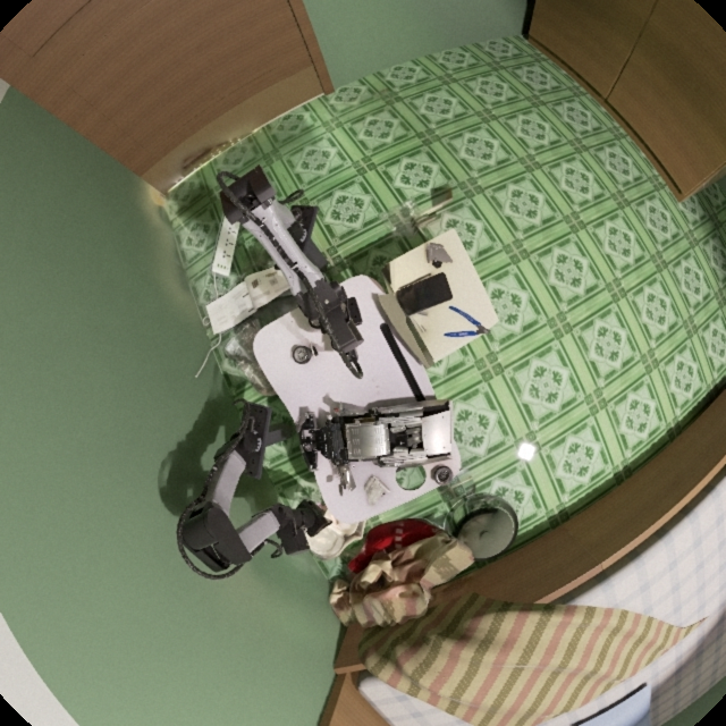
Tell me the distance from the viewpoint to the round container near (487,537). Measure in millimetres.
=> 939
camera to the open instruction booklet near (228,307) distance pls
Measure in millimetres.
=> 1223
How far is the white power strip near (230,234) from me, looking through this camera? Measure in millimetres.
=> 1230
